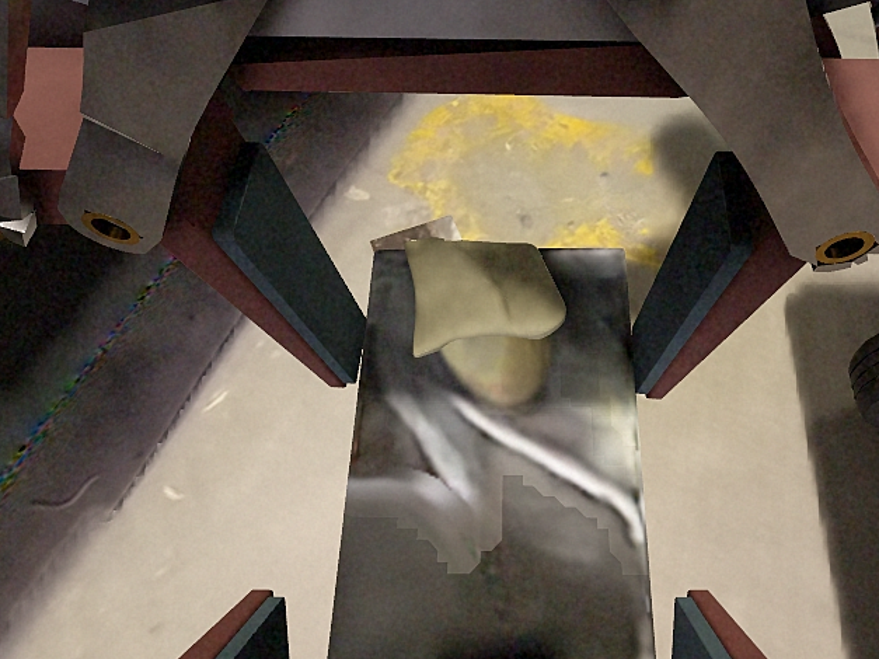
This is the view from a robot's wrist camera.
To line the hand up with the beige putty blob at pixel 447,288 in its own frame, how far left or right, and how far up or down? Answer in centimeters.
To line the gripper up with the beige putty blob at pixel 447,288 in its own frame, it should move 1.0 cm left and 7.3 cm up.
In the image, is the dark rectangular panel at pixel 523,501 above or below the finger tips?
The dark rectangular panel at pixel 523,501 appears above the finger tips in the image.
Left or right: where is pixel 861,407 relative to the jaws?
My answer: right.
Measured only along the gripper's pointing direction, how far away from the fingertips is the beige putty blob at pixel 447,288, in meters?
That'd be 0.025 m.
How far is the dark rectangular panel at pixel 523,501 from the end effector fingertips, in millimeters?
Looks like 24 mm.
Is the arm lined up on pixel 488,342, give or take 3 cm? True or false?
false
